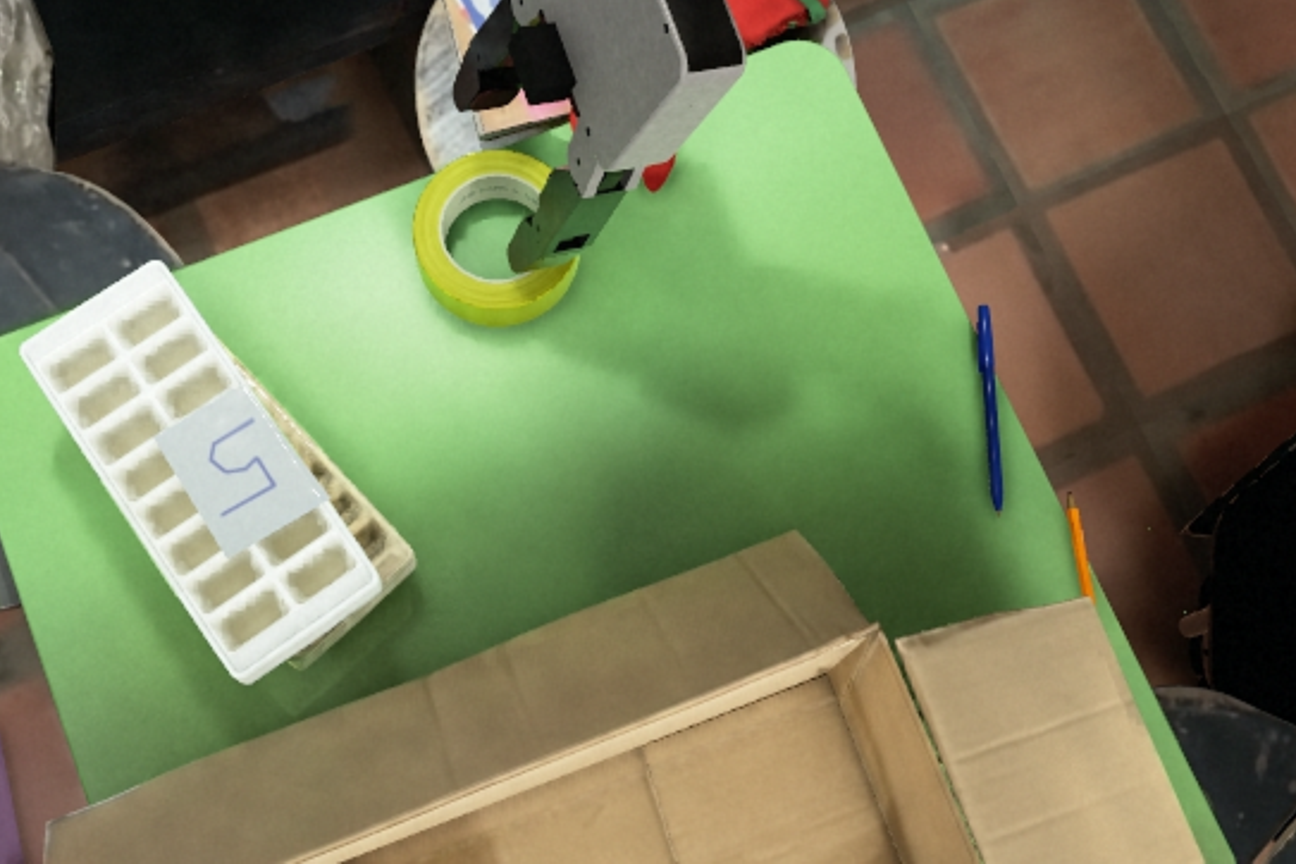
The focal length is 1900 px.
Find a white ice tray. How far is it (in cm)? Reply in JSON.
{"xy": [115, 402], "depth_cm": 115.7}
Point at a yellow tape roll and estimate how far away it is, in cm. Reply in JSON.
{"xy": [457, 194], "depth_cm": 126.4}
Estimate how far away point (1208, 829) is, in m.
1.20
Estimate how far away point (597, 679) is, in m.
1.09
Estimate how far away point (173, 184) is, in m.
2.03
